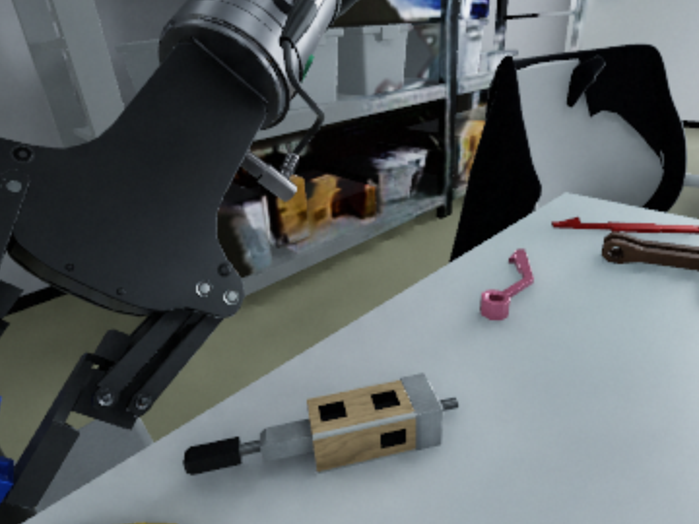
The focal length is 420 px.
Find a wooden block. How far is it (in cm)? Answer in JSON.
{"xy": [338, 435], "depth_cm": 22.0}
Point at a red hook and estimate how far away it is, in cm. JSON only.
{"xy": [684, 229], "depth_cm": 44.3}
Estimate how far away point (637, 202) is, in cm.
98.7
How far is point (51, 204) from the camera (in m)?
0.119
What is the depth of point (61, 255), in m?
0.118
